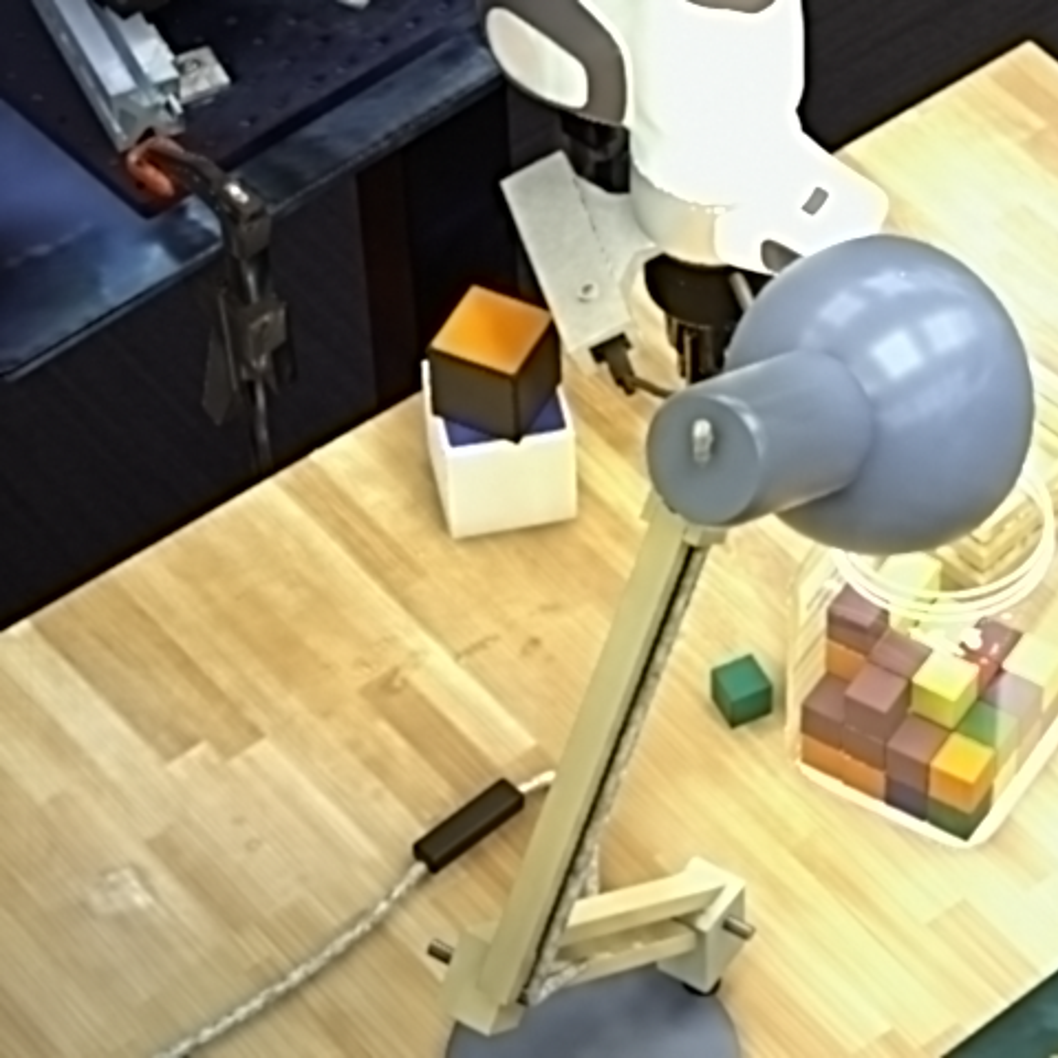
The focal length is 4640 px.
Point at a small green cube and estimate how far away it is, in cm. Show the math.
Location: (739, 702)
Endpoints: (729, 661), (753, 720)
Apparent size = sqrt((753 - 729)**2 + (720 - 661)**2) = 64 px
True size ~ 3.4 cm
Depth = focal length * true size / apparent size = 4640 * 3.4 / 64 = 246.5 cm
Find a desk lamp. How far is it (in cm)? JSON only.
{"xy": [887, 413], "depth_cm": 199.6}
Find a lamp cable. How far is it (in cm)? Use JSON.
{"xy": [448, 847], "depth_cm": 239.4}
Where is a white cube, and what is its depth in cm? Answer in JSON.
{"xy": [486, 503], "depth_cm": 253.5}
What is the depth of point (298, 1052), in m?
2.33
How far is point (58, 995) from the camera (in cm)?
234.7
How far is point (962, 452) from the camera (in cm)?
201.2
